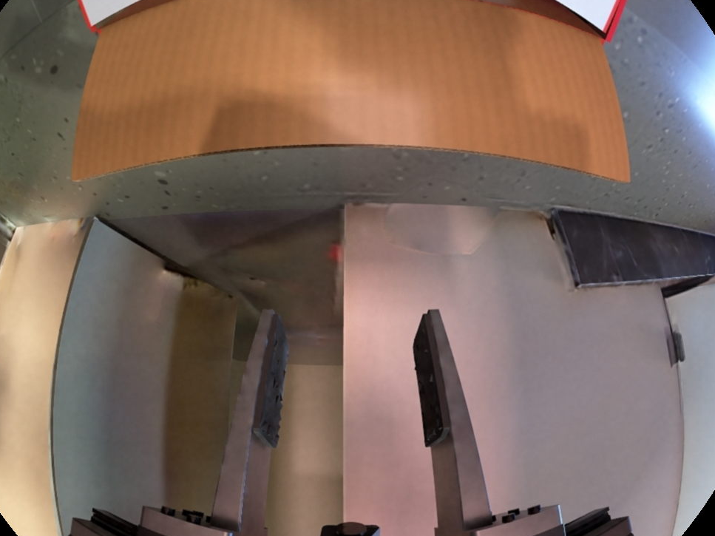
Q1. Estimate how far the spot at column 478, row 127 lies from the spot at column 84, row 321 in the physical scene. Roughly is fine.
A1. About 66cm

Q2. The spot at column 177, row 395: how much farther than the spot at column 235, row 4? Roughly is fine.
A2. About 49cm

Q3. Estimate the distance from the camera to the spot at column 82, row 216. Roughly is fine.
A3. About 45cm

Q4. Is the spot at column 478, row 127 nearer than 20cm to the camera or not? (Y/N)
A4. Y

Q5. For this image, is the camera closer to the spot at column 418, row 273 or not, when compared with the spot at column 391, row 49? (Y/N)
A5. N

Q6. Can you tell how far the spot at column 84, row 321 is from the camera? Roughly is fine.
A6. About 39cm

